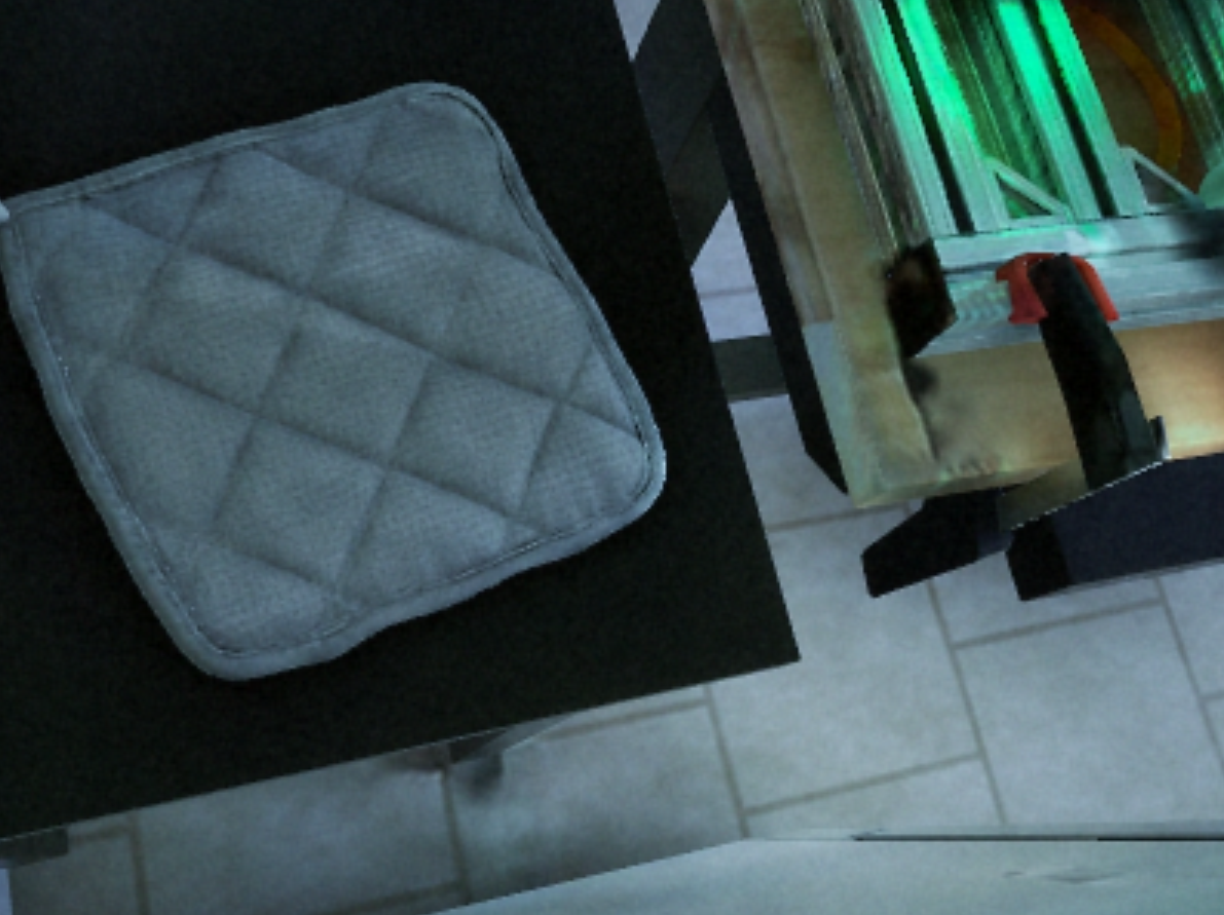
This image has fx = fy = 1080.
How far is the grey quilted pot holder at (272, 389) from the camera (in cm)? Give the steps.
Actual size: about 21.2 cm
Edge pixels: (80, 480), (551, 234)
Size in pixels = sqrt((551 - 80)^2 + (480 - 234)^2) = 531 px
Depth = focal length * actual size / size in pixels = 1080 * 21.2 / 531 = 43.1 cm
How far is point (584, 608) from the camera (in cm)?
42.6
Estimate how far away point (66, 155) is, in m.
0.436
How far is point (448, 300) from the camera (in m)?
0.440
